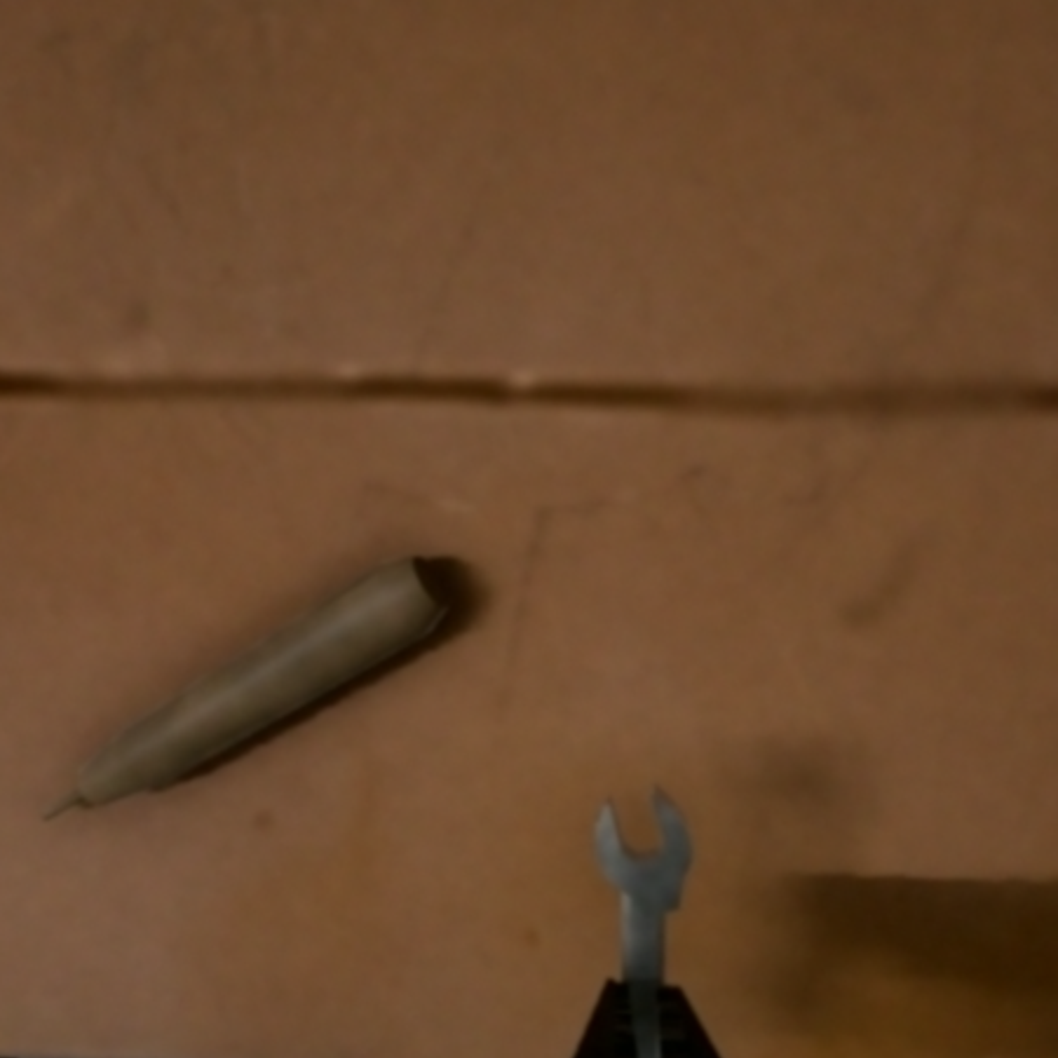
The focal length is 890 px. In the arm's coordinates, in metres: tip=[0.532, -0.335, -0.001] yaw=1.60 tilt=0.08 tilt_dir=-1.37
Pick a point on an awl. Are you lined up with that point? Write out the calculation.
Awl: pixel (310, 646)
Spot straight below the gripper: (653, 855)
Gap right in the picture ≈ -0.063 m
Gap up in the picture ≈ 0.047 m
Picture right, in the arm's axes = (cos(yaw), sin(yaw)) = (cos(1.60), sin(1.60)) = (-0.029, 1.000)
Picture up, in the arm's axes = (-sin(yaw), cos(yaw)) = (-1.000, -0.029)
Move = gap right × picture right + gap up × picture up = -0.063 × (-0.029, 1.000) + 0.047 × (-1.000, -0.029) = (-0.045, -0.064) m
Goal = tip + move = (0.532, -0.335) + (-0.045, -0.064) = (0.487, -0.399) m
Length of the move = √((-0.045)² + (-0.064)²) = 0.078 m
Lined up (within 0.02 m)? 0.078 ≥ 0.02, so no
